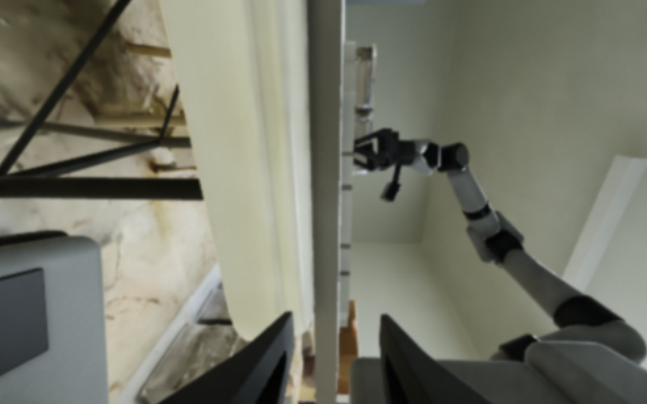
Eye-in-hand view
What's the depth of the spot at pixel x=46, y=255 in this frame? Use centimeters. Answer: The depth is 48.9 cm.
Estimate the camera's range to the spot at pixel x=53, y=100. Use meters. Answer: Estimated at 0.290 m.
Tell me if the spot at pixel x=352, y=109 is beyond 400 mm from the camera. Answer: No.
